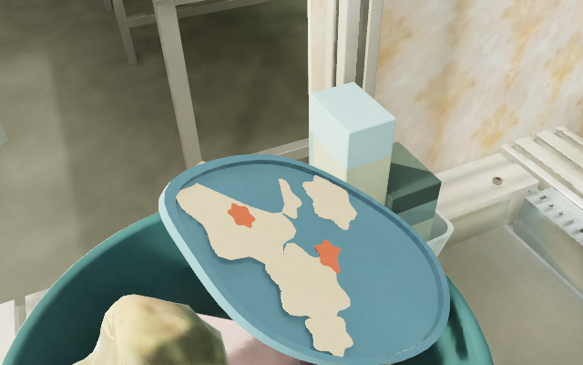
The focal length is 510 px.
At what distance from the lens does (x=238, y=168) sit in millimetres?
244

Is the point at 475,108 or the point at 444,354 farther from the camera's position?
the point at 475,108

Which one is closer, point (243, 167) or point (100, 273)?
point (243, 167)

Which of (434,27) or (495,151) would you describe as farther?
(495,151)

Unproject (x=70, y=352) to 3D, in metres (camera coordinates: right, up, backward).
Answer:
(-0.127, -0.098, -0.292)

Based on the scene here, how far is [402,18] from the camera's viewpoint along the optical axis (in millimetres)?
403

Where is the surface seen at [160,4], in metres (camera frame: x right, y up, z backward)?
(-0.275, 0.375, -1.068)

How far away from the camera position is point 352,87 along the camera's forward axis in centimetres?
34.1

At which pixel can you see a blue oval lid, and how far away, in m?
[303,281], 0.232 m

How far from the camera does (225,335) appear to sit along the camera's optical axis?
0.319 meters

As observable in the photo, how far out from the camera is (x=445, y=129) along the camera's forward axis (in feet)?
1.628

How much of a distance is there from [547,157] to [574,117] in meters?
0.083

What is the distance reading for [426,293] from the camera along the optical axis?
274 mm

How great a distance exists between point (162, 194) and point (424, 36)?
0.294m

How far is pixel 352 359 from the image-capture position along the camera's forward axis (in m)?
0.224

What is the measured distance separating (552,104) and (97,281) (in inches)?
18.95

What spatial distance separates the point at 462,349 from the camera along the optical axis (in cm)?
26.7

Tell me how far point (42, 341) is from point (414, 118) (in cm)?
35.0
